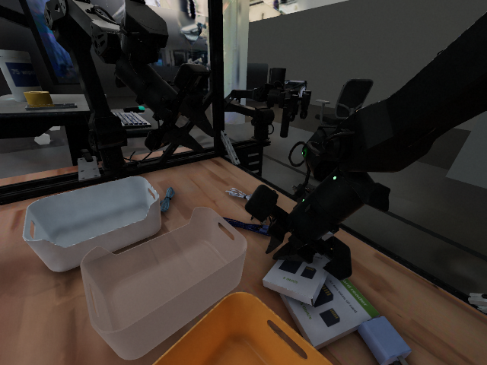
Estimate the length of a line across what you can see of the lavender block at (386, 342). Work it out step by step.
Physical size ≈ 4.0 cm
Endpoints: (372, 352), (398, 334)
Size in the image = sqrt((398 - 372)^2 + (352 - 334)^2) = 32 px
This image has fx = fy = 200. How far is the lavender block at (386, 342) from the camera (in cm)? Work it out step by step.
Depth = focal length * physical size / size in the image = 200 * 4.0 / 32 = 25.0 cm
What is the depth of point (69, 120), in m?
0.799
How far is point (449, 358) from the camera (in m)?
0.255
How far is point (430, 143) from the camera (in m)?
0.176
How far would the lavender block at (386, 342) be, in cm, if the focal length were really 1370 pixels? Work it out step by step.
Depth = focal length * physical size / size in the image = 1370 * 4.0 / 32 = 171.2 cm
